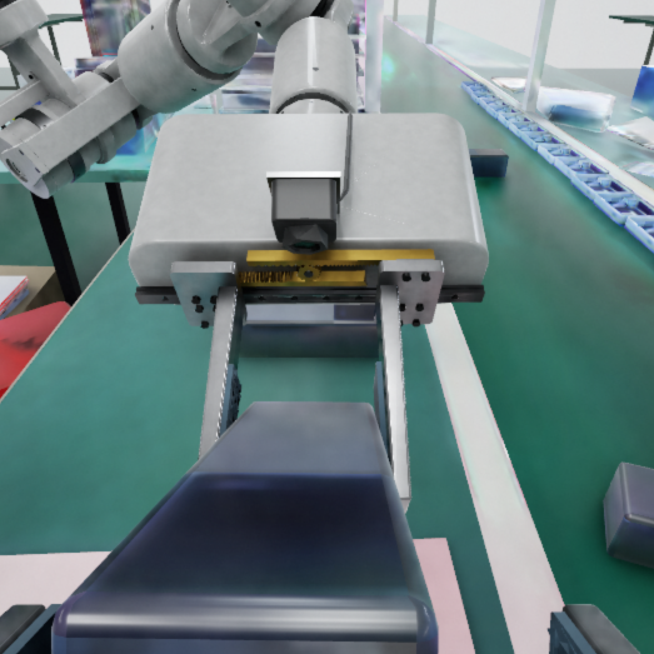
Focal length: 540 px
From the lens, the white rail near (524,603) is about 33 cm away.
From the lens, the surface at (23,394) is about 51 cm away.
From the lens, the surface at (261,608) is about 7 cm away.
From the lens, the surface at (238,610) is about 7 cm away.
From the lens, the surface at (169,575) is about 8 cm away.
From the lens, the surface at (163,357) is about 56 cm away.
